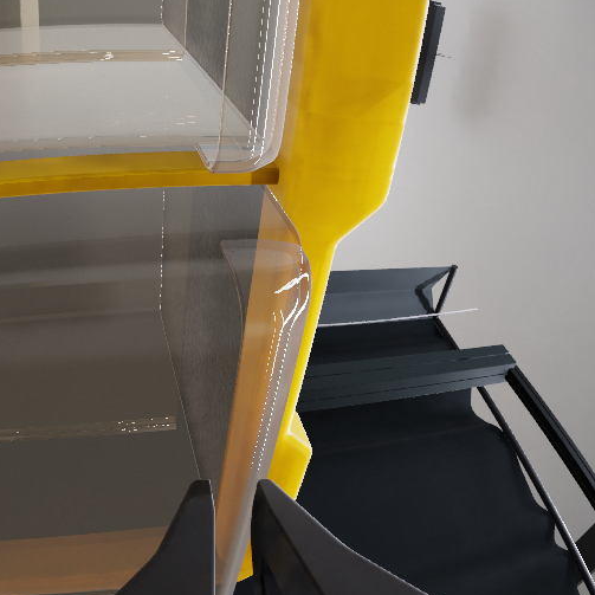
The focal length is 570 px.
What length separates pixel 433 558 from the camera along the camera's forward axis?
128.6 cm

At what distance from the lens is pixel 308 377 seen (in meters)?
1.417

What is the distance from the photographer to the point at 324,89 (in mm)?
83

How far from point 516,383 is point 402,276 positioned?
51.7 cm

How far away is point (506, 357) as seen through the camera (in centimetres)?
163.0

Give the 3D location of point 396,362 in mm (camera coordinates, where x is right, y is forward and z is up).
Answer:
(269, 1520, -170)

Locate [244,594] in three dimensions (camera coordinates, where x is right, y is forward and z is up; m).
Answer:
(-0.096, 1.132, -0.646)

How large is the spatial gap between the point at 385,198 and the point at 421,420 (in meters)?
1.736

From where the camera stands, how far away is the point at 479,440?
5.344 ft

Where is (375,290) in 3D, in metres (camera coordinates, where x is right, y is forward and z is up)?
(0.266, 1.939, 0.025)

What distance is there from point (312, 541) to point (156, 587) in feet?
0.078

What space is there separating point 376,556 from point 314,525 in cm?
136.3

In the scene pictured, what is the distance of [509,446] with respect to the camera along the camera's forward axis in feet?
5.348

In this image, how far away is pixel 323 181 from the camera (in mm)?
91

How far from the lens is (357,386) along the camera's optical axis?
1.431m

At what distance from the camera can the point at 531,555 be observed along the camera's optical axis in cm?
138.0

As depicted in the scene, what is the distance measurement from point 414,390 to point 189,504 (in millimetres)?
1498
